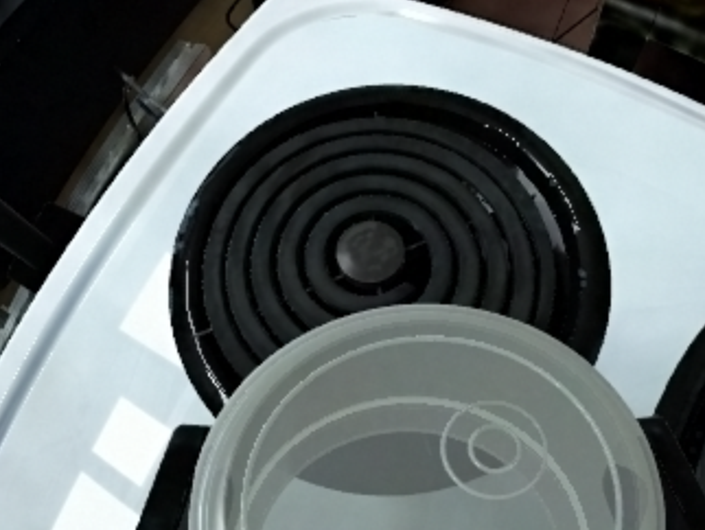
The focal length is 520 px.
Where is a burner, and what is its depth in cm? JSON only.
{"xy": [379, 263], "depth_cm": 20.8}
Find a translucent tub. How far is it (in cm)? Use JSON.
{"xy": [325, 500], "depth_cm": 6.9}
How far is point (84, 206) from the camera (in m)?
0.40
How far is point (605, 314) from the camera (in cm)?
19.9
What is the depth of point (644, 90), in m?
0.25
